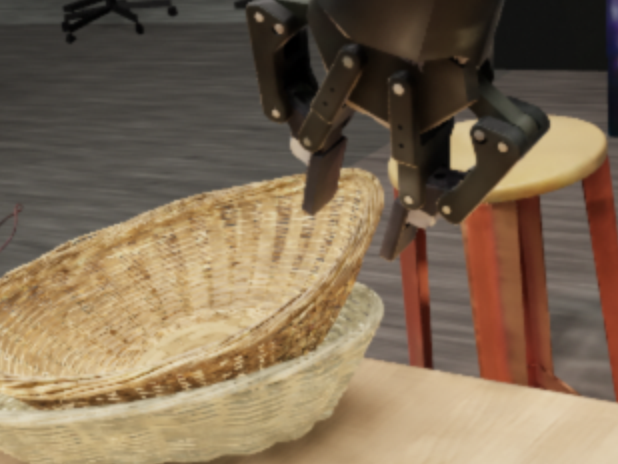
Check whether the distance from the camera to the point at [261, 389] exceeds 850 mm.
No.
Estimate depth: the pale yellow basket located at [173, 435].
Approximately 655 mm.
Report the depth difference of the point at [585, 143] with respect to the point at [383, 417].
Approximately 1372 mm.
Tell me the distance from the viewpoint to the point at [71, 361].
Approximately 733 mm.
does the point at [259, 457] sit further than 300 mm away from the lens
Yes.
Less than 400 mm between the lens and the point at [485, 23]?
No.
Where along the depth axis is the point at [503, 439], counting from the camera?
Approximately 669 mm.
